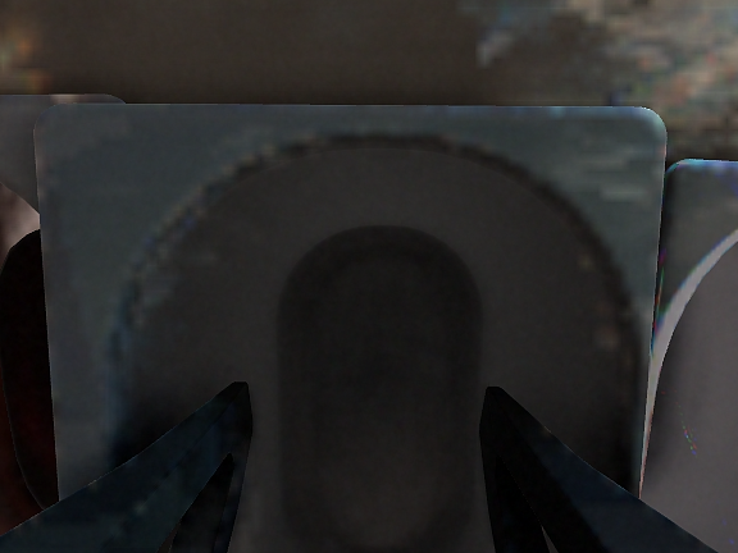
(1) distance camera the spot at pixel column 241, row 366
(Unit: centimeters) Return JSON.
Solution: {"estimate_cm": 13.5}
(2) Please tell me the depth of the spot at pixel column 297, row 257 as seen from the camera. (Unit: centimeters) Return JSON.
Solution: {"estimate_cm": 16.2}
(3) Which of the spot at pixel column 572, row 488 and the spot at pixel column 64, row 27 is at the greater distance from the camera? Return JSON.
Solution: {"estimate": "spot at pixel column 64, row 27"}
